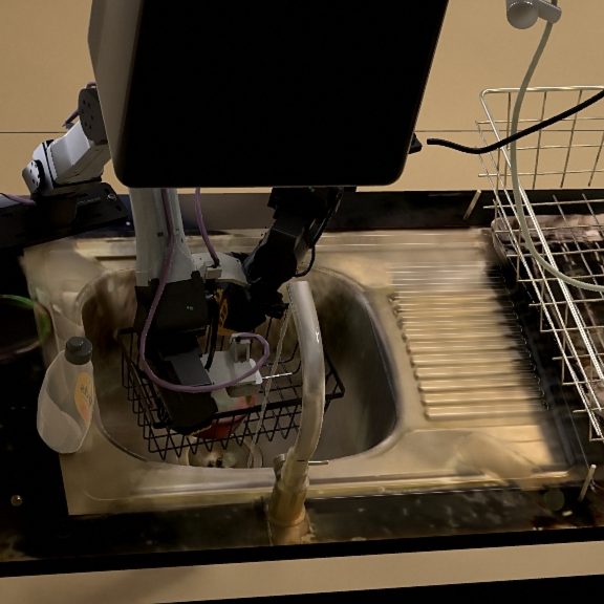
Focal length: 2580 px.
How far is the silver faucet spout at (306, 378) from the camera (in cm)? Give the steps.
True size ≈ 21.6 cm
Endpoints: (304, 281), (308, 460)
Size in the image = sqrt((308 - 304)^2 + (460 - 281)^2) = 179 px
Depth = focal length * true size / size in the image = 2580 * 21.6 / 179 = 311.3 cm
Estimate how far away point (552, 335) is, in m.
3.47
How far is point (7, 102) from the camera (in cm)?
483.6
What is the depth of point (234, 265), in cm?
335.6
